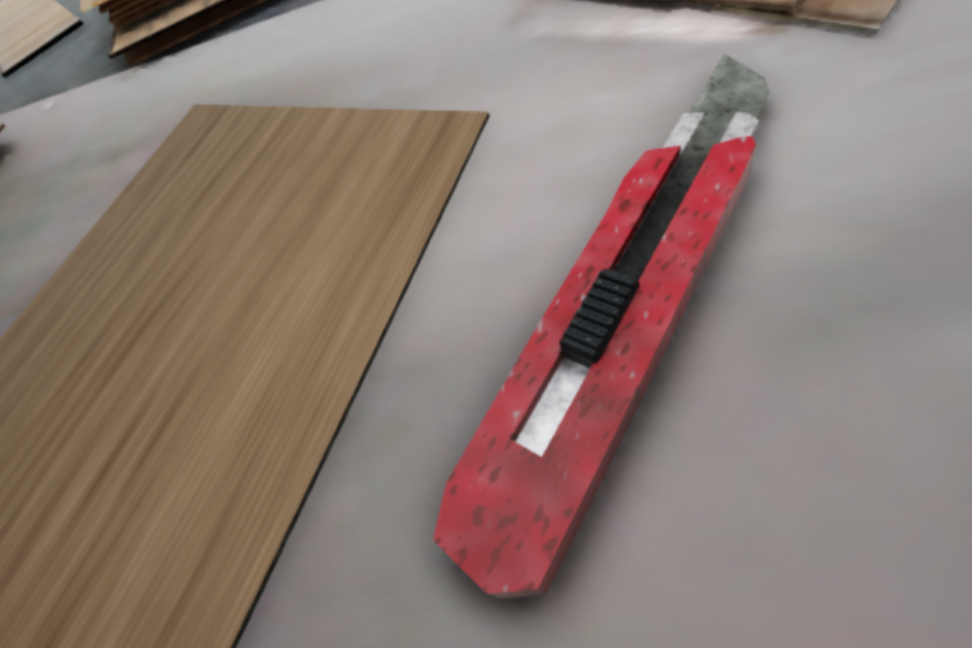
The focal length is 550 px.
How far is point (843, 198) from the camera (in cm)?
14.3
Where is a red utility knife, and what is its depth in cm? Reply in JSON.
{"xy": [517, 463], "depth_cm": 11.9}
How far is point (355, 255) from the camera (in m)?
0.179
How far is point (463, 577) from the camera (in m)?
0.119
